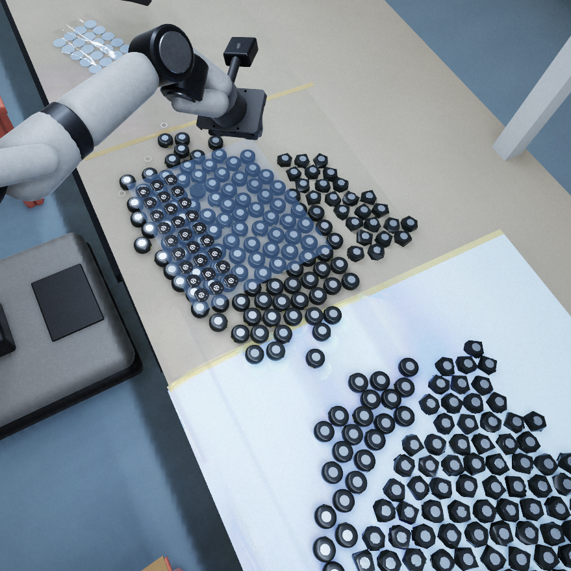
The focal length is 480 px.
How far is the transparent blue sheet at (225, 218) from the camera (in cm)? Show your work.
Physical size: about 25.7 cm
Edge pixels: (161, 250), (288, 188)
Apparent size = sqrt((288 - 161)^2 + (250 - 188)^2) = 141 px
Depth = focal length * physical size / apparent size = 480 * 25.7 / 141 = 87.5 cm
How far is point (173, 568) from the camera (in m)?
1.254
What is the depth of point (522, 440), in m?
0.686
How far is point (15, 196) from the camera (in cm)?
49.5
